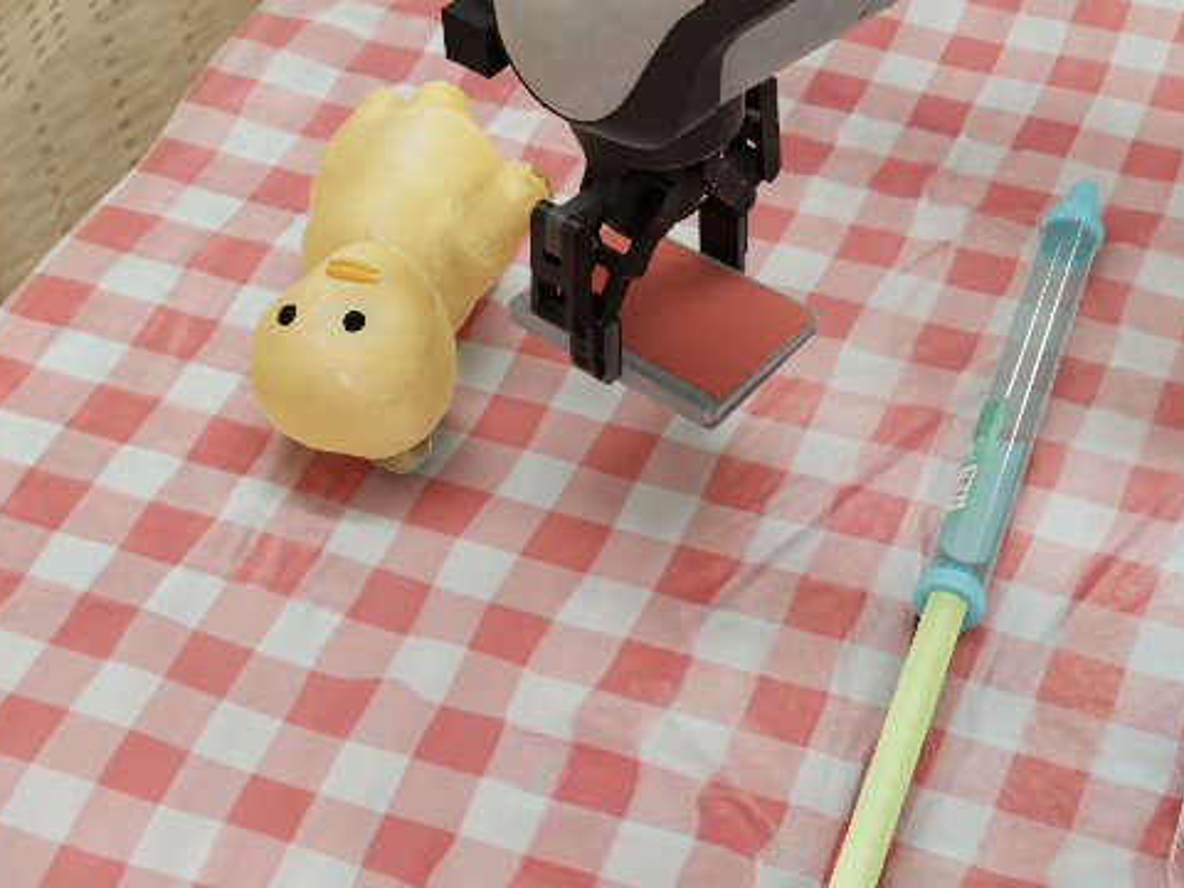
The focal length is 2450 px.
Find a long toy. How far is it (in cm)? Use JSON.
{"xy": [980, 484], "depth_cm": 111.5}
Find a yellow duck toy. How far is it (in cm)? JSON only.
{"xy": [371, 388], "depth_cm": 111.7}
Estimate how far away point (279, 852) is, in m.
1.023
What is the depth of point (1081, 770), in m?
1.035
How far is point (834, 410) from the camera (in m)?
1.197
